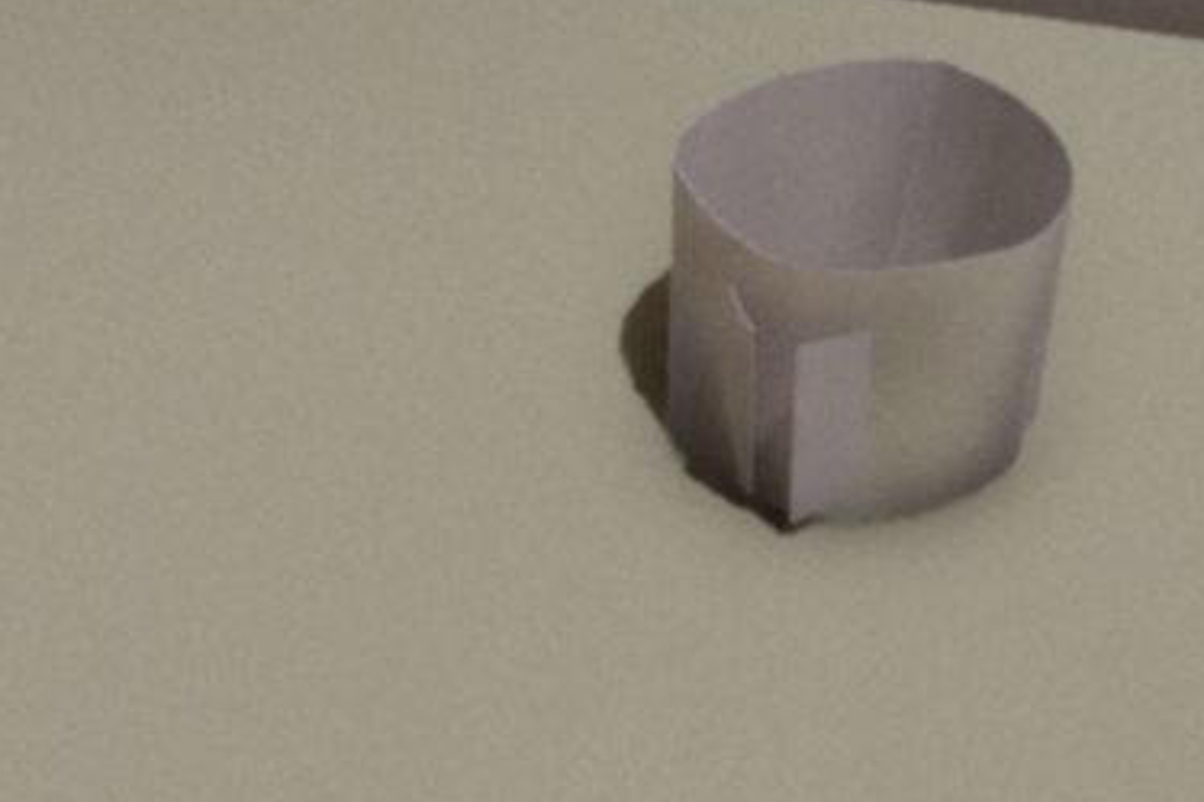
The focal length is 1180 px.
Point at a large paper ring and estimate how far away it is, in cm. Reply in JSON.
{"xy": [787, 291], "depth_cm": 13.2}
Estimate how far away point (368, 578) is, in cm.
14.2
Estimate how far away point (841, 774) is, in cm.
12.9
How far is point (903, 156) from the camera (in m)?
0.182
